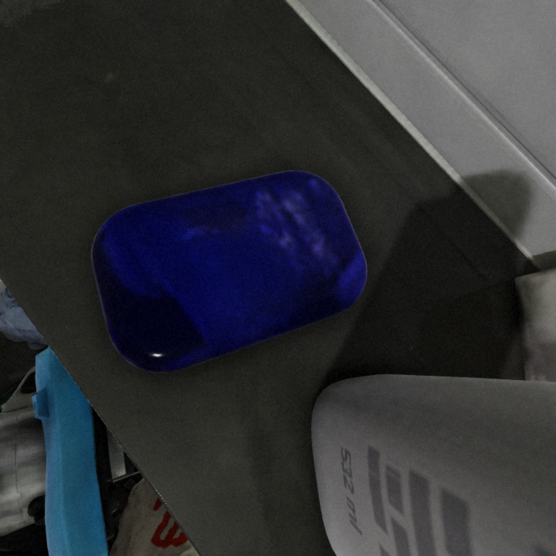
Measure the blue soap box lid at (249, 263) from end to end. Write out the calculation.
Actual span ≈ 10.5 cm
Edges: (100, 301), (356, 237)
Span in the image = √((356 − 100)² + (301 − 237)²) = 264 px
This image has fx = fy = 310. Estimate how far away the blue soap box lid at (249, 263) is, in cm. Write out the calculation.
Distance = focal length × actual span / span in the image = 310 × 10.5 / 264 = 12.3 cm
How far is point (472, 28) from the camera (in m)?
0.131
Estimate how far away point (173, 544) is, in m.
0.671
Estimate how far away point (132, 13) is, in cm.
17.0
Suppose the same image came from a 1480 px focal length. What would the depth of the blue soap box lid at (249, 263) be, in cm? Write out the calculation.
Distance = focal length × actual span / span in the image = 1480 × 10.5 / 264 = 58.9 cm
